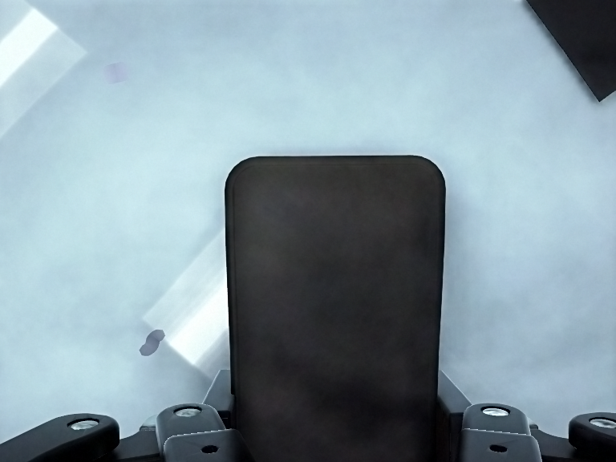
Range to the black rounded block at (350, 361)? 13.1cm
From where this photo was taken, how far away is point (60, 441)? 9.7cm
Using depth, how far is the black rounded block at (350, 361) from point (170, 91)? 9.0cm
How far does the camera sit from point (363, 124)? 16.3cm
What's the range from the camera to point (170, 91)? 16.2cm
What is the depth value of point (448, 127)? 16.3cm
Range to point (593, 176)? 16.3cm
10cm: is point (580, 13) farther than that from the camera? True or false? true
